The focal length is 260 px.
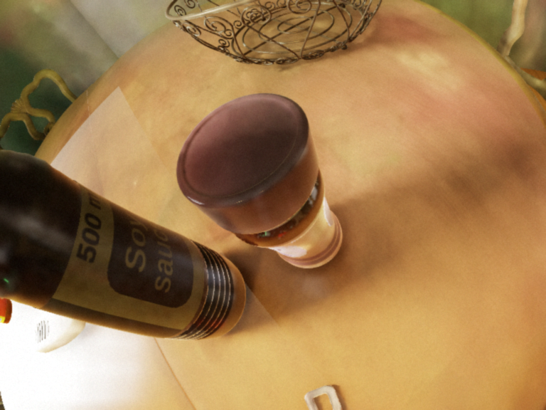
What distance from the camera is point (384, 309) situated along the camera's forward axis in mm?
147

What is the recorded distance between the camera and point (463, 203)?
15.6 centimetres

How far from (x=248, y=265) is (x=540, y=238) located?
0.757ft

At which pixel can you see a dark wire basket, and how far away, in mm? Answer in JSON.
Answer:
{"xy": [342, 5], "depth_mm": 317}

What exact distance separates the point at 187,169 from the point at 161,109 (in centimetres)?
31.9

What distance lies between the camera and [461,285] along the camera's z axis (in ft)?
0.441

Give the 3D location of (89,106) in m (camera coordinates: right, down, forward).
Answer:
(-0.466, -0.251, 0.517)

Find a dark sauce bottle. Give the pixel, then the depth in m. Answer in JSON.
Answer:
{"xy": [163, 290], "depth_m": 0.105}

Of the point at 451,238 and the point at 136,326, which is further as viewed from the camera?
the point at 451,238

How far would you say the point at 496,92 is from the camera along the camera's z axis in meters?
0.180

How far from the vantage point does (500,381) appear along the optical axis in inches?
3.70

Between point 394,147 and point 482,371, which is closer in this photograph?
point 482,371

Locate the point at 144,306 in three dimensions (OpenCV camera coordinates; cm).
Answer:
(-5.5, 4.3, 9.7)

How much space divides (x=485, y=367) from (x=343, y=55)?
0.330 m

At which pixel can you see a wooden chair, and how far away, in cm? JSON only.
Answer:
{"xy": [18, 109], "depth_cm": 71.6}

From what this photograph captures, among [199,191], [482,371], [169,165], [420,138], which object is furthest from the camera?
[169,165]

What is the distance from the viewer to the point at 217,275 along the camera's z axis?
147mm

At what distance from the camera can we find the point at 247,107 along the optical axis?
91 millimetres

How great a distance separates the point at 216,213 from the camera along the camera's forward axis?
8.0 centimetres

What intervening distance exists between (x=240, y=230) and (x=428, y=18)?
15.83 inches
